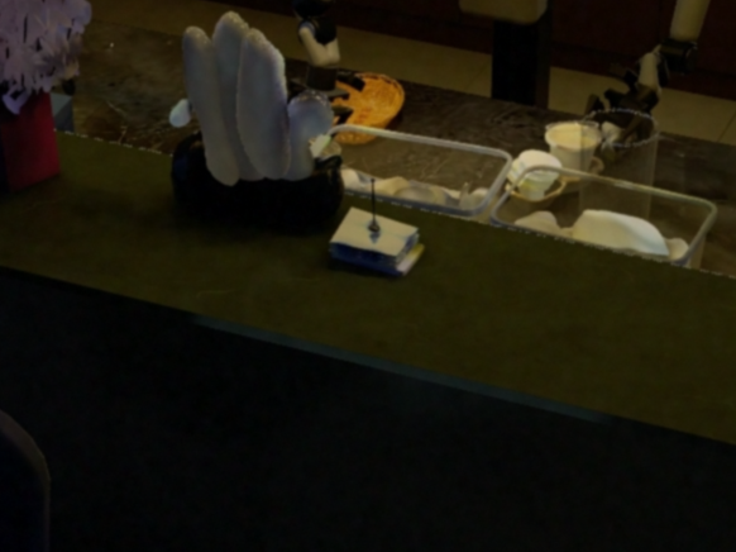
- How much distance separates the camera from the spot at pixel [338, 384]?
[1] 7.82 metres
[2] 2.43 metres
[3] 5.30 metres
[4] 3.59 metres
- 4
- I need the actual distance from the clear storage bin near [673, 218] to the napkin stand near [367, 232], not the on-screen one.
[1] 0.99 metres
[2] 1.72 metres
[3] 0.56 metres
- 3
- For this image, determine the depth of the spot at pixel [514, 336].
[1] 8.42 metres
[2] 5.36 metres
[3] 13.23 metres
[4] 3.41 metres
- 4
- Distance of the spot at pixel [139, 331] relative to the spot at pixel [516, 348]?
[1] 0.31 metres
[2] 0.69 metres
- 2
- Find the distance between the napkin stand near [367, 232] and the camera.
[1] 1.68 metres
[2] 0.79 metres
[3] 3.59 metres
- 3
- depth of the spot at pixel [516, 348]
[1] 3.38 metres
[2] 1.85 metres
- 1
